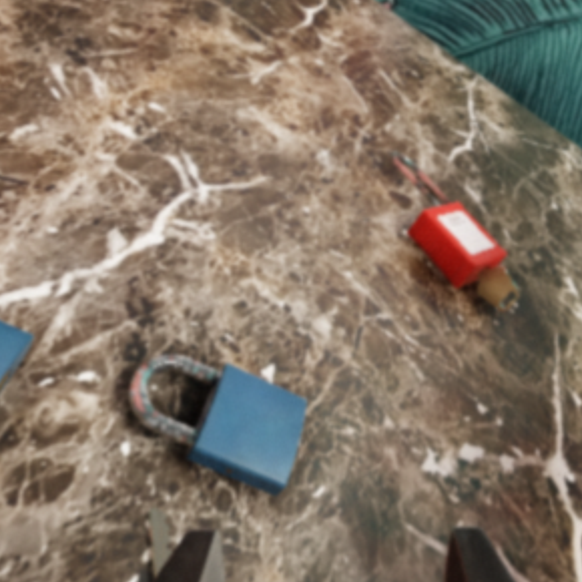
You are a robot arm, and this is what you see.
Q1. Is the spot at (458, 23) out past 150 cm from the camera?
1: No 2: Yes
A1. 1

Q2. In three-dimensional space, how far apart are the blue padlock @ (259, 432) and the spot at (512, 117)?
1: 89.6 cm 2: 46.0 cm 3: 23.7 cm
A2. 2

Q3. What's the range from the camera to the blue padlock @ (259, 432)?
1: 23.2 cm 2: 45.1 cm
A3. 1

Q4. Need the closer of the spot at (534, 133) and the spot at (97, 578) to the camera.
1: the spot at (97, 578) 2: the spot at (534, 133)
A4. 1

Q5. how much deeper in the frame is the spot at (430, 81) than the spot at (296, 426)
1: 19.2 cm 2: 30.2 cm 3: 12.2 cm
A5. 2

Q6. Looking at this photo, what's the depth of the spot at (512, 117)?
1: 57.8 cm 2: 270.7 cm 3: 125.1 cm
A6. 1

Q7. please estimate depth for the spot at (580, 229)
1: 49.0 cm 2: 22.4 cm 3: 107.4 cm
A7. 1

